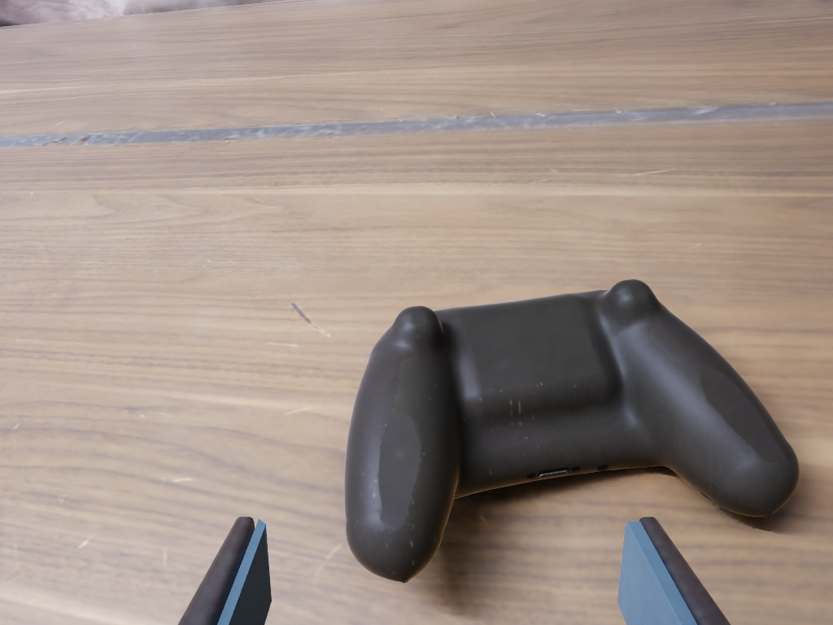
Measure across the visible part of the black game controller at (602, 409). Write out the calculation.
True size ≈ 14.7 cm
Edges: (345, 456), (746, 383)
Size in the image = √((746 - 345)² + (456 - 383)²) = 408 px
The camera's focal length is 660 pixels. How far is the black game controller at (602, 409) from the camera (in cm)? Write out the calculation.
Depth = focal length · true size / size in the image = 660 · 14.7 / 408 = 23.8 cm
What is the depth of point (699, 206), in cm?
37.3
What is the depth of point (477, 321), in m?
0.27
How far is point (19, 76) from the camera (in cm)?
69.7
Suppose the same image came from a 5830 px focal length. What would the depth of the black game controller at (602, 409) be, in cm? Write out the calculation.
Depth = focal length · true size / size in the image = 5830 · 14.7 / 408 = 210.1 cm
